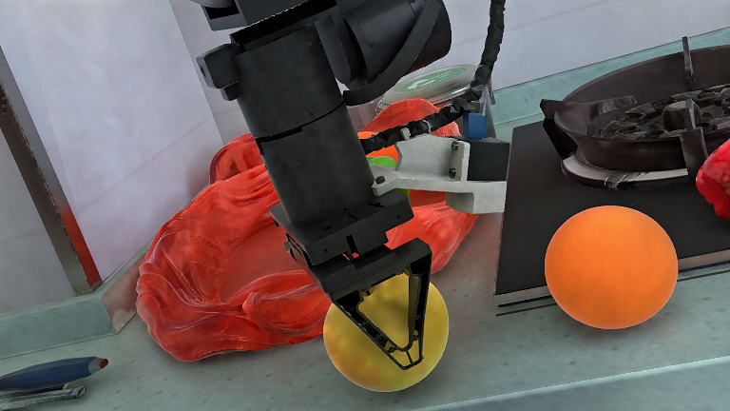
Q1. how far between pixel x=245, y=269 and pixel x=334, y=105
Give it in millimeters.
A1. Approx. 414 mm.

Q2. What distance is the toy orange at x=588, y=250 from the camera at, in millimeters?
A2. Approx. 487 mm.

Q3. Tell me the distance from the camera to pixel x=334, y=105. Give it in millimeters.
A3. Approx. 461 mm.

Q4. What is the depth value of pixel x=387, y=275, in millimeters?
A4. Approx. 451 mm.

Q5. need distance pixel x=387, y=275 to the toy orange at x=588, y=250
Give it in millimeters.
A5. Approx. 126 mm.

Q6. Find the real distance, not the image one, between pixel x=622, y=132 and pixel x=402, y=179. Give it in millimeters.
A6. Approx. 366 mm.

Q7. Is pixel x=402, y=179 less than 200 mm away from where the picture was taken?
A7. No.

Q8. How far away does pixel x=245, y=269 sit from the point where this was shot, in millimeters?
A8. Approx. 843 mm.

